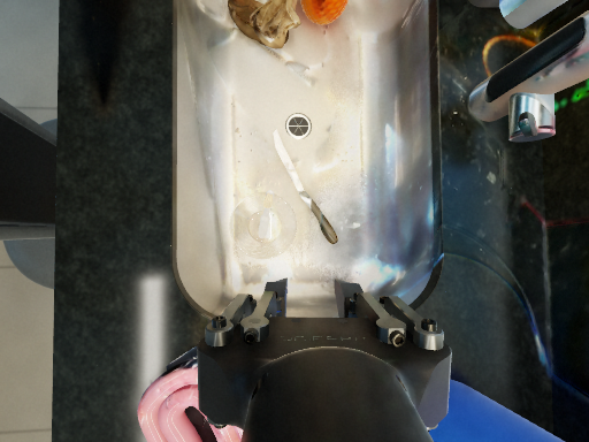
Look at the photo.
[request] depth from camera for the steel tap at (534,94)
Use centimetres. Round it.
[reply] 33 centimeters
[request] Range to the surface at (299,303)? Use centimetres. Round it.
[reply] 47 centimeters
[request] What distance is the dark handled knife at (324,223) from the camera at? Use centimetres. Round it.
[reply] 52 centimeters
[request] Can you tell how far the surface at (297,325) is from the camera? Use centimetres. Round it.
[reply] 13 centimeters
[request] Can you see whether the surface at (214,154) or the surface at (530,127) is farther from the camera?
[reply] the surface at (214,154)
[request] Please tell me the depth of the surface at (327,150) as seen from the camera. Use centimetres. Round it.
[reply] 54 centimeters
